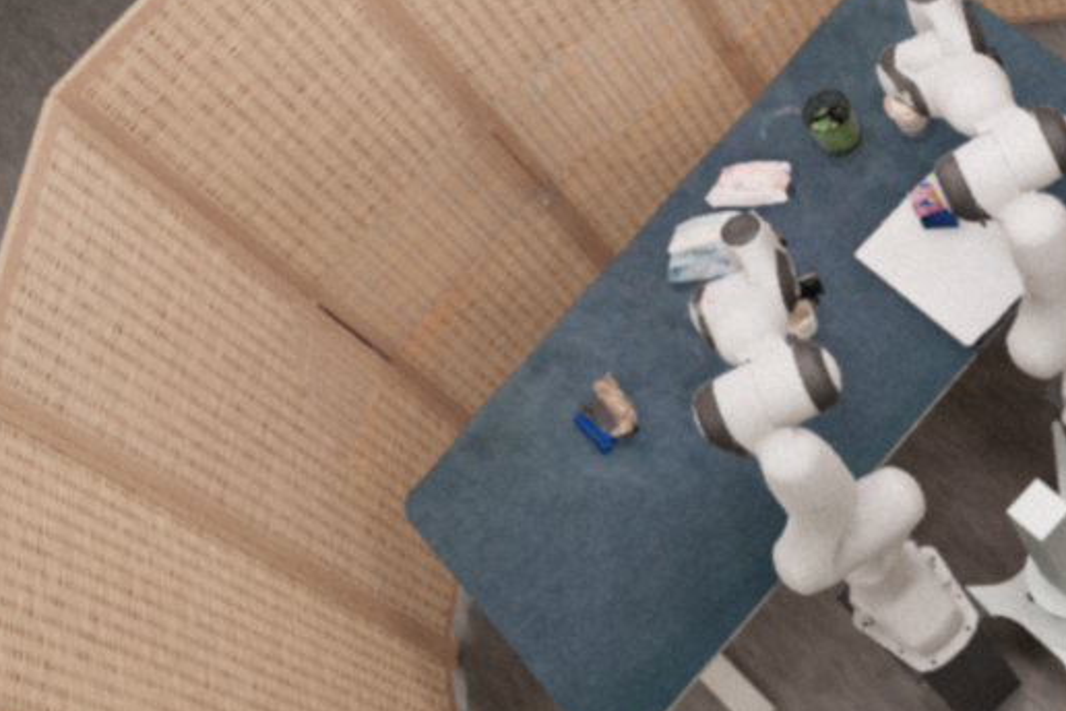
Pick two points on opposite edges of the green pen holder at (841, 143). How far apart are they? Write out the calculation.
Physical size: about 13.1 cm
Edges: (818, 93), (844, 154)
Size in pixels = sqrt((844 - 818)^2 + (154 - 93)^2) = 66 px
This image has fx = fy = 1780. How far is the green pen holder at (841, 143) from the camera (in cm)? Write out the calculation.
Depth = focal length * physical size / size in pixels = 1780 * 13.1 / 66 = 353.3 cm
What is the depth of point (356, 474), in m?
3.69
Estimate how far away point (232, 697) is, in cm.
305.5
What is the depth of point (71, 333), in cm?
287.4
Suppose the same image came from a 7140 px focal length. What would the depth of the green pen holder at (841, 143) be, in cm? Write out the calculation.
Depth = focal length * physical size / size in pixels = 7140 * 13.1 / 66 = 1417.2 cm
